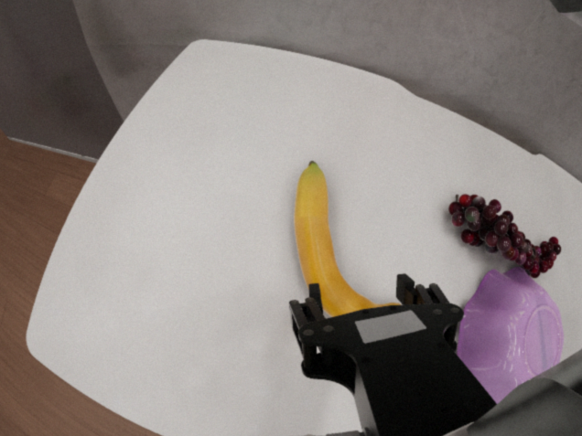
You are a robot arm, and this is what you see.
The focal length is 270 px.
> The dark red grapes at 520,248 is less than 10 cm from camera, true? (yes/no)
no
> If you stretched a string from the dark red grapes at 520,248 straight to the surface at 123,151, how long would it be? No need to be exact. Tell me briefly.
56 cm or so.
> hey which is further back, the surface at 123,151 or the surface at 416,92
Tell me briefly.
The farther one is the surface at 416,92.
